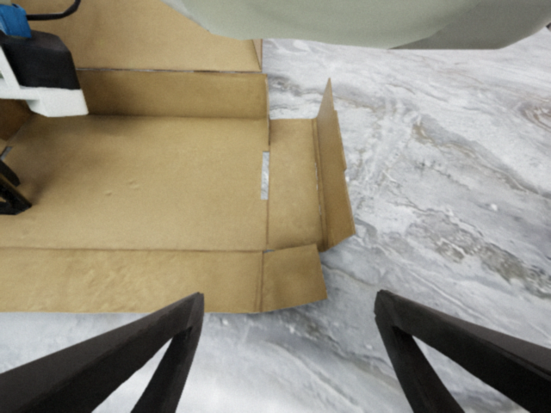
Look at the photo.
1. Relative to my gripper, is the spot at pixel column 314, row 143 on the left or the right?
right
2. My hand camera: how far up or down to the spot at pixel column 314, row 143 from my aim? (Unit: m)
up by 0.087
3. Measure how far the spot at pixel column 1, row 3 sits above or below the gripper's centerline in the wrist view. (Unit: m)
up by 0.152
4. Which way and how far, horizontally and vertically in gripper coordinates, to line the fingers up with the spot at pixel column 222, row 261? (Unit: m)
left by 0.049, down by 0.013
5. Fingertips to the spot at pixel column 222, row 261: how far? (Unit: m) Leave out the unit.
0.084
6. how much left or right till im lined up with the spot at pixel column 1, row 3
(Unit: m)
left by 0.162
